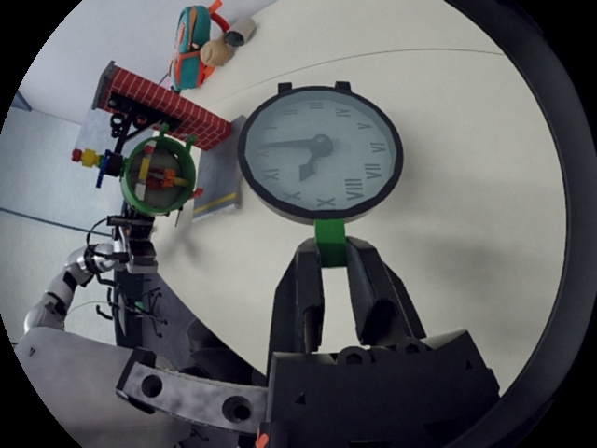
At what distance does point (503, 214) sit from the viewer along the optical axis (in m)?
0.11

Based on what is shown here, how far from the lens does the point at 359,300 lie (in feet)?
0.24

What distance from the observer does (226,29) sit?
455 mm

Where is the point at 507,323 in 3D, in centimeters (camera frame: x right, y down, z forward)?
(15.5, 7.3, 9.2)

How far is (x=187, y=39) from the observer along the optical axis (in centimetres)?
35.1

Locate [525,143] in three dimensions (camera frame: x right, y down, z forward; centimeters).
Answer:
(18.8, -6.7, 9.6)

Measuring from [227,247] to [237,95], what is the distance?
27.9 cm

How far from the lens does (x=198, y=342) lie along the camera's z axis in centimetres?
40.4

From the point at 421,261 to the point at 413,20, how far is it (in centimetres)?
30.3

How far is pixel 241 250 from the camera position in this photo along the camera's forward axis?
0.26 metres

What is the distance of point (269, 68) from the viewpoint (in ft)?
0.99

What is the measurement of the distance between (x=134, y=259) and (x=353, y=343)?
11.50 inches

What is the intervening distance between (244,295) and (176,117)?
254mm

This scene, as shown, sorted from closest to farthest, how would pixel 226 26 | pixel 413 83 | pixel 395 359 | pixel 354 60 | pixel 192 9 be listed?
1. pixel 395 359
2. pixel 413 83
3. pixel 354 60
4. pixel 192 9
5. pixel 226 26

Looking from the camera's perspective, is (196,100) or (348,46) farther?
(196,100)

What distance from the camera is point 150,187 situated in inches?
8.92

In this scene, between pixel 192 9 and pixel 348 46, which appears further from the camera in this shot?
pixel 192 9
